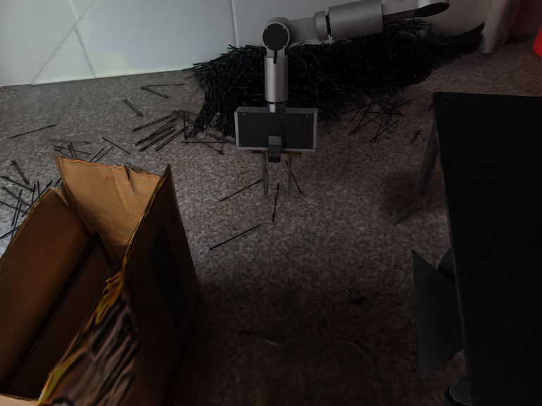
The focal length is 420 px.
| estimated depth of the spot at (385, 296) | 75 cm |
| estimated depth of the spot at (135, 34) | 126 cm |
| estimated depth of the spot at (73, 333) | 65 cm |
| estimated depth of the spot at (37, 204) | 59 cm |
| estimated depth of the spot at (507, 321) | 36 cm |
